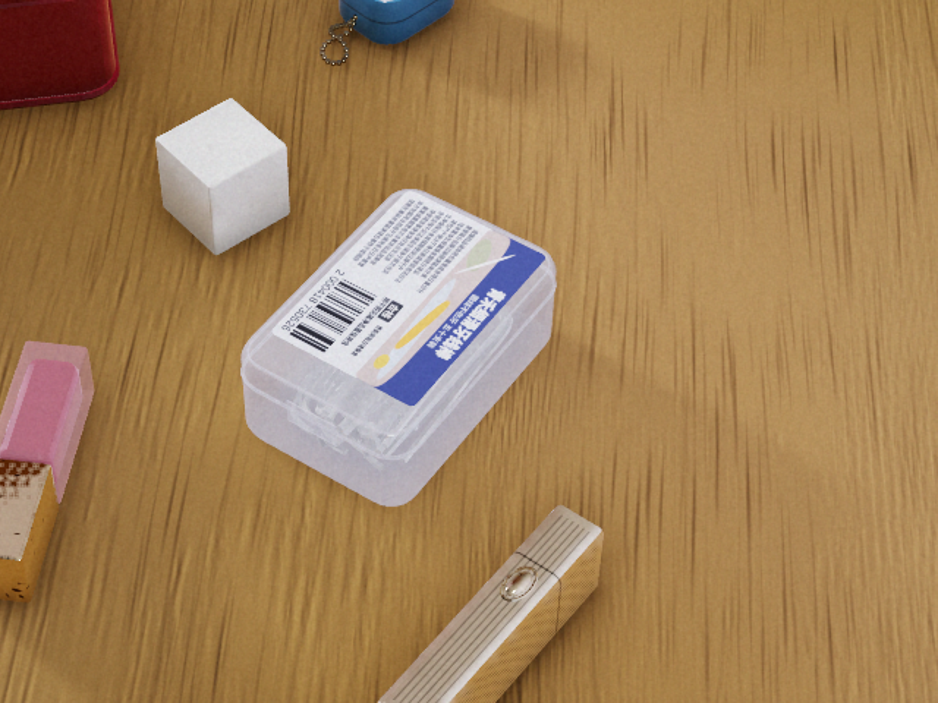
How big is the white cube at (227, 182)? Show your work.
Real size ≈ 4.3 cm
Endpoints: (191, 118), (256, 232)
Size in the image = √((256 − 191)² + (232 − 118)²) = 131 px
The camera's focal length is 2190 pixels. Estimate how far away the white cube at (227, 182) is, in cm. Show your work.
Distance = focal length × real size / size in the image = 2190 × 4.3 / 131 = 71.9 cm
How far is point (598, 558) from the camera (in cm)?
61.4
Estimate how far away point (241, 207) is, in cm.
70.8
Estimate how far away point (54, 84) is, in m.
0.759
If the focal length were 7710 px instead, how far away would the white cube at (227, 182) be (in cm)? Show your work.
Distance = focal length × real size / size in the image = 7710 × 4.3 / 131 = 253.1 cm
